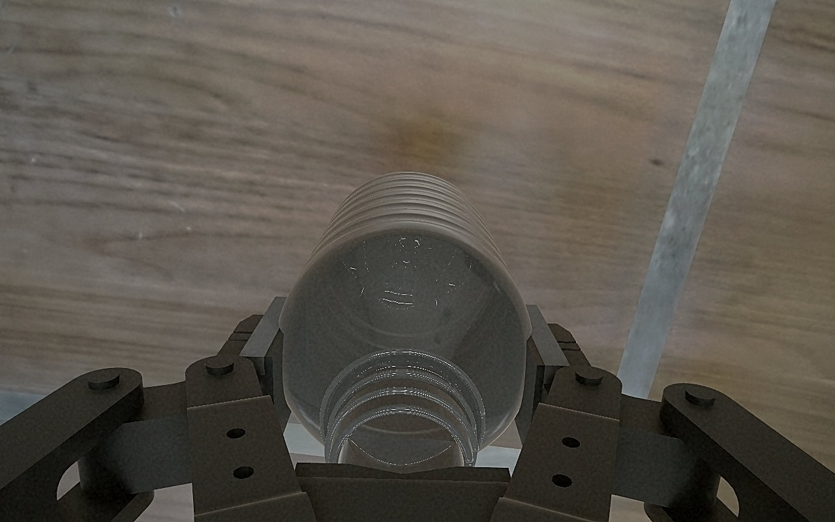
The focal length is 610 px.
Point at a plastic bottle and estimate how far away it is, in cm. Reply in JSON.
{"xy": [363, 379], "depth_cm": 10.3}
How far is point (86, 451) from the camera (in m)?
0.09
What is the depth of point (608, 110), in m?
0.26
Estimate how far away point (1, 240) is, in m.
0.27
